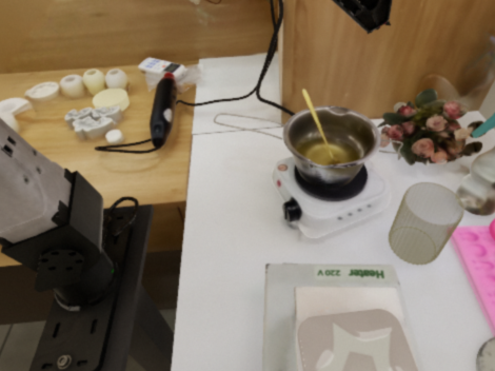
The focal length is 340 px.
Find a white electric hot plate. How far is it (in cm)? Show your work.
Pixel: (312, 210)
Opposite edges: (280, 197), (390, 200)
Size in pixels = sqrt((390 - 280)^2 + (200 - 197)^2) = 110 px
True size ≈ 14.7 cm
Depth = focal length * true size / size in pixels = 340 * 14.7 / 110 = 45.4 cm
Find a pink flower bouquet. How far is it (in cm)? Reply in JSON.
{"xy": [416, 130], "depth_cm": 52.1}
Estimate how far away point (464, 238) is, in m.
0.43
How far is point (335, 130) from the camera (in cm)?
47.6
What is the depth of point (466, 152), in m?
0.50
